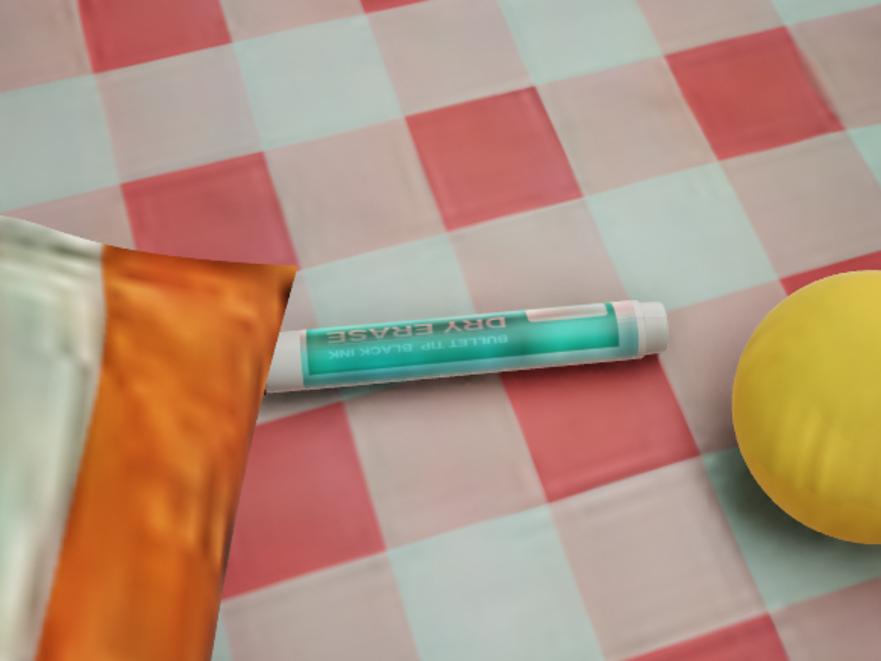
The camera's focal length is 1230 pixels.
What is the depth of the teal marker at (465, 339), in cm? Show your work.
Physical span ≈ 1.5 cm
Opposite edges: (463, 315), (468, 374)
Span in the image = sqrt((468 - 463)^2 + (374 - 315)^2) = 59 px
Distance from the camera = focal length * physical span / span in the image = 1230 * 1.5 / 59 = 31.3 cm
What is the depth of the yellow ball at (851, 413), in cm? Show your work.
Physical span ≈ 5.9 cm
Opposite edges: (851, 271), (851, 541)
Span in the image = 541 - 271 = 270 px
Distance from the camera = focal length * physical span / span in the image = 1230 * 5.9 / 270 = 26.9 cm
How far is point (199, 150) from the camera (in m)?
0.345
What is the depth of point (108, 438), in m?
0.173
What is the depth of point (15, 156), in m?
0.342
